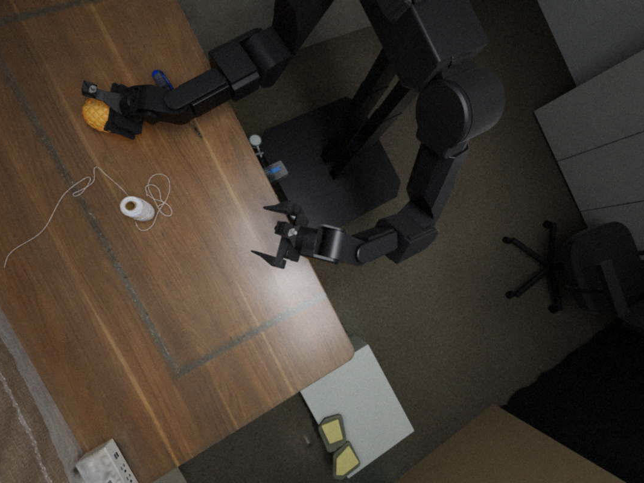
What's the distance to the spot at pixel (480, 217) from the camera position? Roughly is fine. approximately 208cm
The white string spool at (136, 207) — depth? Roughly is fine. approximately 79cm
Give me the direct distance from the pale grey square platform at (363, 430) to the white string spool at (136, 207). Roughly is fine. approximately 146cm
